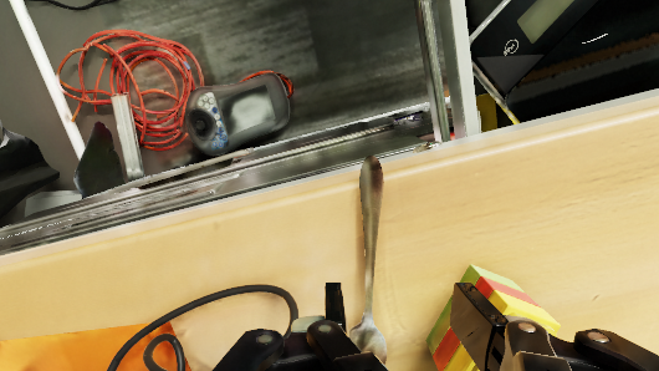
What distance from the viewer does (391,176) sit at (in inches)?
9.59

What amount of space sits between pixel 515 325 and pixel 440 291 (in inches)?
5.63

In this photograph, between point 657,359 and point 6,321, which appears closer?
point 657,359

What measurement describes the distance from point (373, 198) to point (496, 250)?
0.294 feet

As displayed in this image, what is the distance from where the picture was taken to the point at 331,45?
113.4 cm

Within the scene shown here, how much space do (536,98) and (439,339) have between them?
0.217 metres

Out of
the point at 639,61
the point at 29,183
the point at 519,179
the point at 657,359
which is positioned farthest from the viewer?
the point at 29,183

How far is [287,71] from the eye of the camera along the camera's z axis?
1.144 meters

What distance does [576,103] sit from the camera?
0.346 metres

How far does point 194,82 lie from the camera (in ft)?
3.766

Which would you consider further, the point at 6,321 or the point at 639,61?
the point at 639,61

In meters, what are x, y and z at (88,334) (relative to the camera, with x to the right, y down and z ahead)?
(-0.178, 0.112, 0.260)

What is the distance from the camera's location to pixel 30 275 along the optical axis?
253mm

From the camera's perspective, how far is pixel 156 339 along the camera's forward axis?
0.242 metres

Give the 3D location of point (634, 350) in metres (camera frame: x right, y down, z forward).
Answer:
(0.085, 0.048, 0.104)

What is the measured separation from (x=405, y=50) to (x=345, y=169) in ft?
3.024

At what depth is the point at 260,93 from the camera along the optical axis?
1.082 meters
